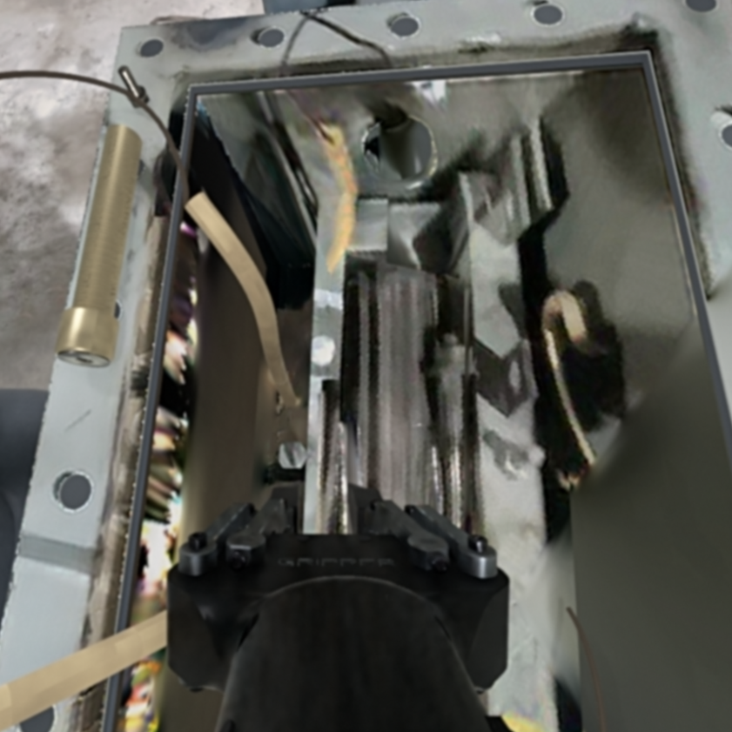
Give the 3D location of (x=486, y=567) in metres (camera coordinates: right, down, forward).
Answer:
(0.029, 0.054, 0.111)

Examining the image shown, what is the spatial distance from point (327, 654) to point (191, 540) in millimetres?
57

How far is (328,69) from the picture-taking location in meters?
0.219

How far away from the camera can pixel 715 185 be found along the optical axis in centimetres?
20.6

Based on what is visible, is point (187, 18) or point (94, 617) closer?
point (94, 617)

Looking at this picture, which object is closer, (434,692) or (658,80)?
(434,692)

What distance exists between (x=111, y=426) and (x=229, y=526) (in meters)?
0.083

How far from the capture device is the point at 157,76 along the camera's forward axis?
8.42 inches

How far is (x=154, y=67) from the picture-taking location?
0.707 feet

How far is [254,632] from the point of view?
75mm

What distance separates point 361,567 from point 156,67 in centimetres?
27.4

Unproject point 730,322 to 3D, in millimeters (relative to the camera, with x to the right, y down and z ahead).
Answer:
(141, -16, 188)

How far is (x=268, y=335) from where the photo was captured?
0.754 feet

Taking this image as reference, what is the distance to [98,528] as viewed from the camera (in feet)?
0.487

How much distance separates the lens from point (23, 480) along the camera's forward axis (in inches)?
19.34

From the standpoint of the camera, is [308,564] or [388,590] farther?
[308,564]

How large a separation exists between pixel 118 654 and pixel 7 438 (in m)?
0.597
